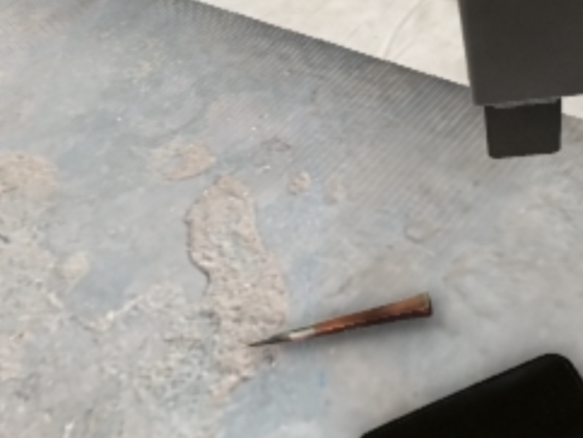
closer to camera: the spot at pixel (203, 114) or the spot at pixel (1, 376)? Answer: The spot at pixel (1, 376).
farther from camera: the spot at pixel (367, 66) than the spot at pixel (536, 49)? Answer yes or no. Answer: Yes.
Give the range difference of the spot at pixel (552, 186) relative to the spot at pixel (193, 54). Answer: -0.192 m.
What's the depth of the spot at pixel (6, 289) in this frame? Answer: 0.463 m.
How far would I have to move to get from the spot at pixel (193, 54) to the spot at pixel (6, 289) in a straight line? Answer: 0.234 m.
